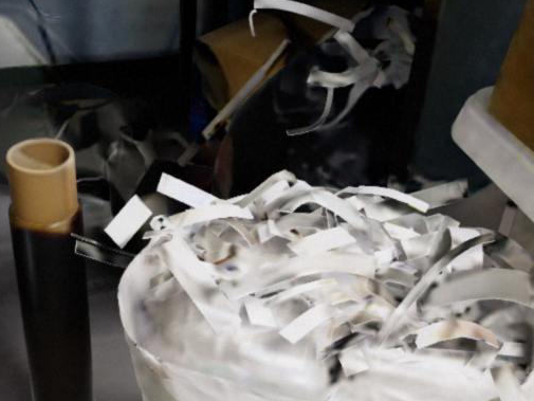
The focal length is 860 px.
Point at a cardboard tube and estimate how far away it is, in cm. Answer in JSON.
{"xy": [68, 336], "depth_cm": 131.0}
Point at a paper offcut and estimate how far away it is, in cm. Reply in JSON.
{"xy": [450, 327], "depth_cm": 73.2}
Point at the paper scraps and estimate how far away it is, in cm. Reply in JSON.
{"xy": [291, 267], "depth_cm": 77.4}
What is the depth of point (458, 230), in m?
0.829
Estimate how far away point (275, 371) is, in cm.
74.1
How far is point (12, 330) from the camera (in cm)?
169.9
